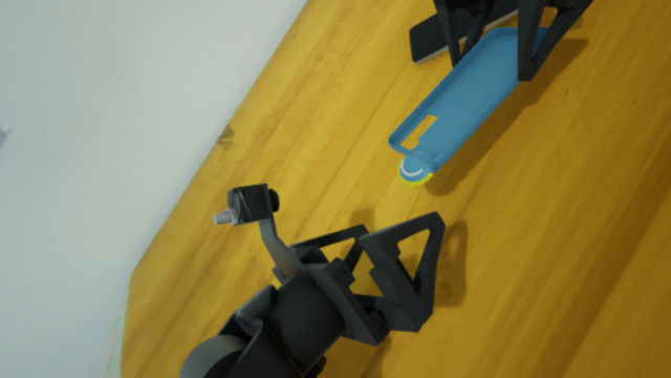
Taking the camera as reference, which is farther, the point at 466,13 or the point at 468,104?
the point at 466,13

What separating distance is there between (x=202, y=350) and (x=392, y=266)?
0.138 meters

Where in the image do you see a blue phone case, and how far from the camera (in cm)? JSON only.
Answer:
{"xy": [479, 99], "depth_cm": 36.1}

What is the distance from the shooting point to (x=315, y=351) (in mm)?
260

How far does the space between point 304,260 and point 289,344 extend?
2.65 inches

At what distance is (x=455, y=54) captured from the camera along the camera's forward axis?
39.7 centimetres

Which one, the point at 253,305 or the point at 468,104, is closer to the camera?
the point at 253,305

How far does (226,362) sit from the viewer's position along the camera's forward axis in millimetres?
229

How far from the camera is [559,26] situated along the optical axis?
32.2cm

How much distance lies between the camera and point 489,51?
0.397m

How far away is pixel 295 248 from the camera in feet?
1.115

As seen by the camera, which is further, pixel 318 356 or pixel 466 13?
pixel 466 13

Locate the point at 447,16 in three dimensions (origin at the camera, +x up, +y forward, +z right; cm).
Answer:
(16.8, 38.0, 10.9)

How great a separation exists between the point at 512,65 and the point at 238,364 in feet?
1.106

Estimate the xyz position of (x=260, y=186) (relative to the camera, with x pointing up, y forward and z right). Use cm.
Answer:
(0.2, 27.4, -5.3)

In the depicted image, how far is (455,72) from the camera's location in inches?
15.86

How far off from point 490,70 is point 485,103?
4.7 centimetres

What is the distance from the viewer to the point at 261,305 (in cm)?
25.9
